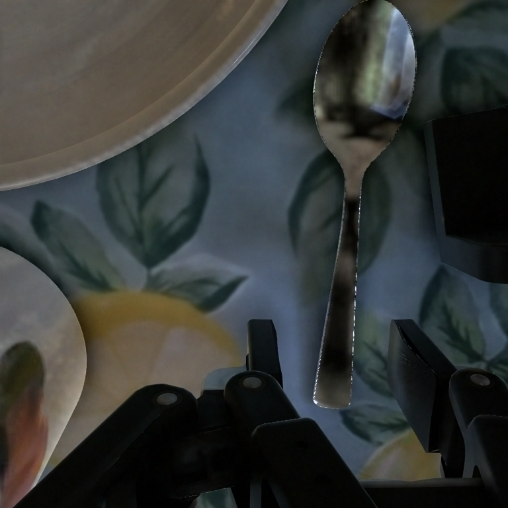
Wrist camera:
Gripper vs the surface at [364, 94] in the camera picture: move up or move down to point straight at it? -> up
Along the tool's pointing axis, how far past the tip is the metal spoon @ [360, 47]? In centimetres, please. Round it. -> 1 cm
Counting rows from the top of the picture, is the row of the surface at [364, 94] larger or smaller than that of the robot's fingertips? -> smaller
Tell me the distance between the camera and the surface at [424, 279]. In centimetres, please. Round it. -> 19 cm
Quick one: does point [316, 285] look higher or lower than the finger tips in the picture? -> higher
